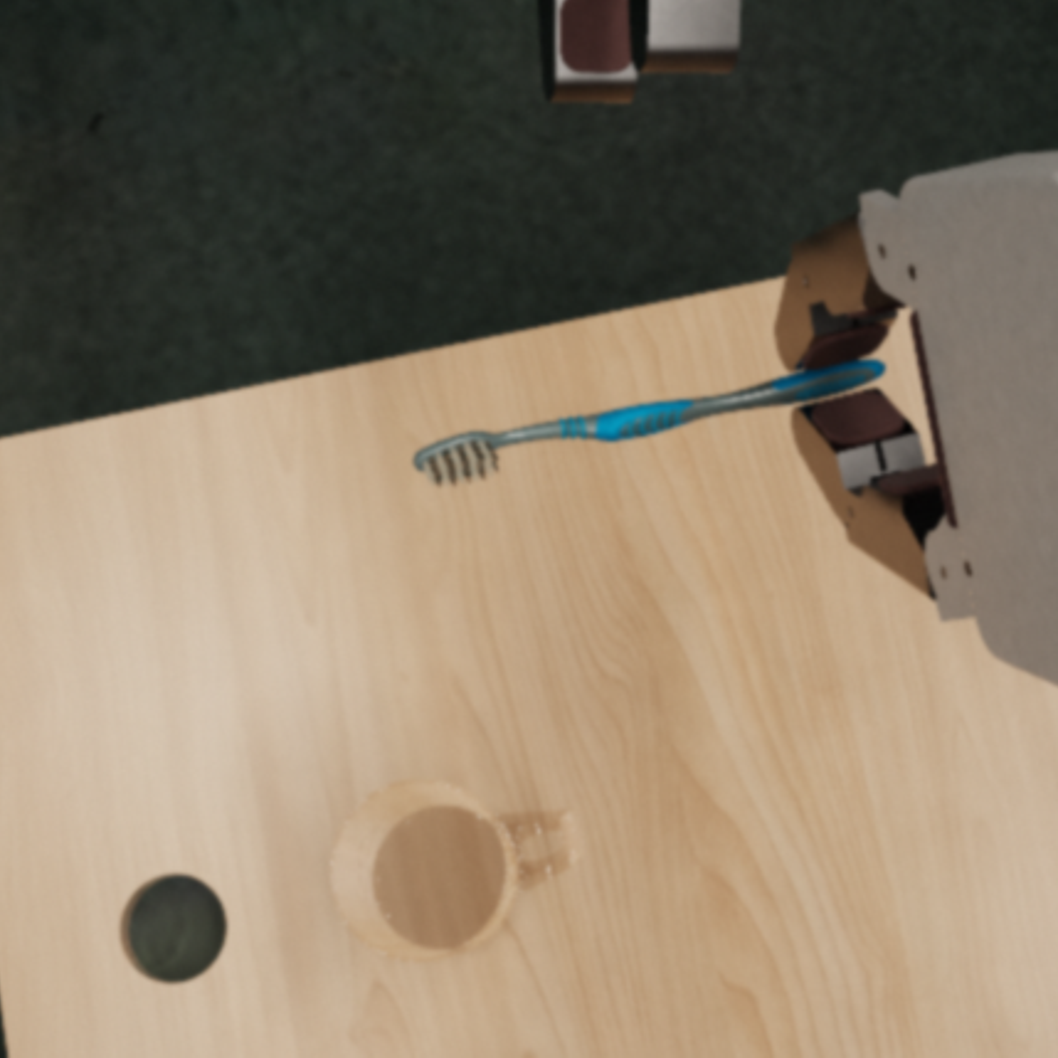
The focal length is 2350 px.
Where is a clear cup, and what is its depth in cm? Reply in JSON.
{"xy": [415, 842], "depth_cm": 109.3}
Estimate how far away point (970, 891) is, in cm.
108.0
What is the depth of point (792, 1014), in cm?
107.3
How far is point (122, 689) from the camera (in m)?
1.118
